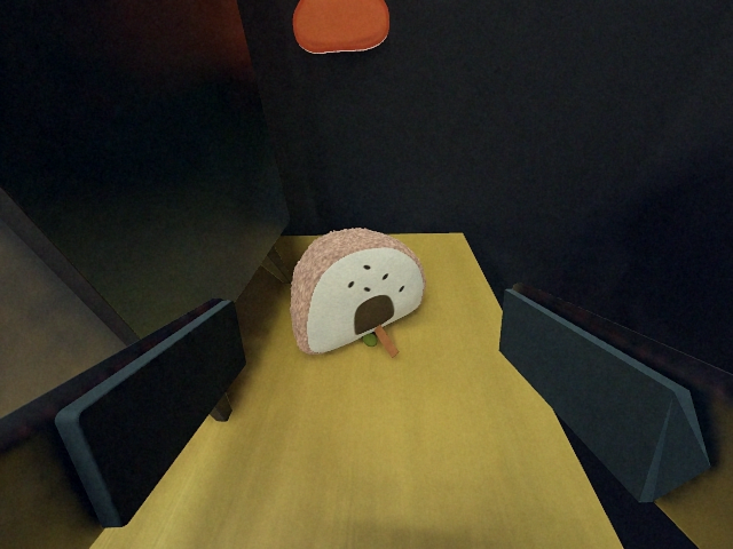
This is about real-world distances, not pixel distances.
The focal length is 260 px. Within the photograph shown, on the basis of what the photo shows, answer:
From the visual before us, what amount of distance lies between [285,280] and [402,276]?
244mm

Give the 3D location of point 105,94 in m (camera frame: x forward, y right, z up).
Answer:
(0.160, -0.162, 0.112)

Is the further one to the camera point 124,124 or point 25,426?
point 124,124

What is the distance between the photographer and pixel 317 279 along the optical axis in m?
0.33

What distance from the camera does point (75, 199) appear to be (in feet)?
0.47

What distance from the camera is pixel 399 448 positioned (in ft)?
0.90

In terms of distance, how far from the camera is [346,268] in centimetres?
33.9

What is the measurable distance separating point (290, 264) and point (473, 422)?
43.7 centimetres

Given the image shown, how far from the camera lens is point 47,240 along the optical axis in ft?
0.44

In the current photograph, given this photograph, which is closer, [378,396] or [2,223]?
[2,223]

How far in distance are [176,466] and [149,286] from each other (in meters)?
0.21

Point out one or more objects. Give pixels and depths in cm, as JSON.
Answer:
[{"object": "pink plush toy", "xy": [340, 304], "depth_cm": 34.3}]

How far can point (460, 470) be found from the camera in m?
0.26

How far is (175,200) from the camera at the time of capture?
0.697ft

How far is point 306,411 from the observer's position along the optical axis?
1.013 ft

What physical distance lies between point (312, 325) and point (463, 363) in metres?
0.21

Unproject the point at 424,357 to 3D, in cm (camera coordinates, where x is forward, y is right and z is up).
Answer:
(36.0, 8.1, -11.7)

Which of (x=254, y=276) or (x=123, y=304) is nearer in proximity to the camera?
(x=123, y=304)
